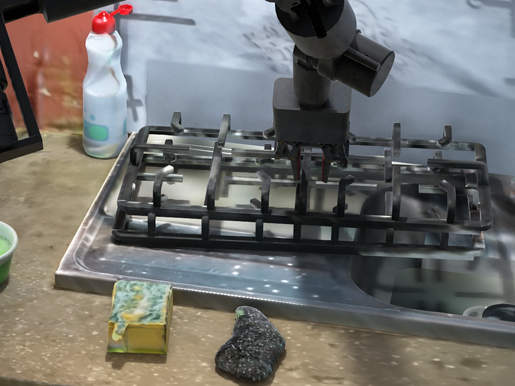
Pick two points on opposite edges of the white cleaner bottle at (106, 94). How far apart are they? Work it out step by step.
Real size ≈ 6.4 cm
Edges: (83, 94), (126, 94)
Apparent size = 126 - 83 = 43 px
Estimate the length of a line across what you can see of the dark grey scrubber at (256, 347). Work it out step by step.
Real size ≈ 6.3 cm
Edges: (231, 336), (278, 357)
Apparent size = √((278 - 231)² + (357 - 336)²) = 51 px
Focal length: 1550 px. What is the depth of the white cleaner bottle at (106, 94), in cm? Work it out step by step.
Depth = focal length × real size / apparent size = 1550 × 6.4 / 43 = 230.7 cm
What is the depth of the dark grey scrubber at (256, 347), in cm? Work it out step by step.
Depth = focal length × real size / apparent size = 1550 × 6.3 / 51 = 191.5 cm
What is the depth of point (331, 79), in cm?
176.7
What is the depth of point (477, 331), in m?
1.921
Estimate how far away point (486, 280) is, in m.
2.234
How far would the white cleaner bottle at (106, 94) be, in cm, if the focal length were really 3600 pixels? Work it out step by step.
Depth = focal length × real size / apparent size = 3600 × 6.4 / 43 = 535.8 cm
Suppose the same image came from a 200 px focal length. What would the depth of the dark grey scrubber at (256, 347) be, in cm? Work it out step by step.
Depth = focal length × real size / apparent size = 200 × 6.3 / 51 = 24.7 cm
